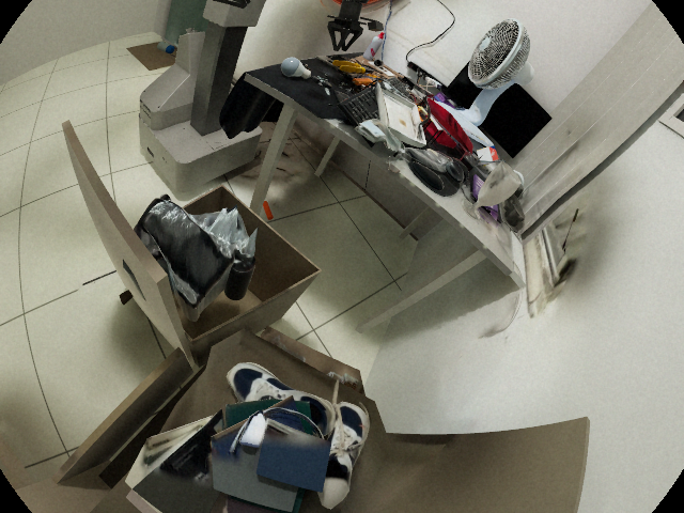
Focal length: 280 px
From the viewpoint of this photo, pixel <277, 127> is 701 mm away.
The camera is separated from pixel <193, 34> by 806 mm.
The depth of the black silver bag at <186, 248> is 519 mm.
Along the camera's viewing axis, pixel <454, 94> is 1036 mm out.
Between the black keyboard at <362, 100> and pixel <425, 214>, the one that comes first in depth is the black keyboard at <362, 100>.
Looking at pixel <401, 112> and pixel <232, 200>, what sits nearer the lens is pixel <401, 112>.
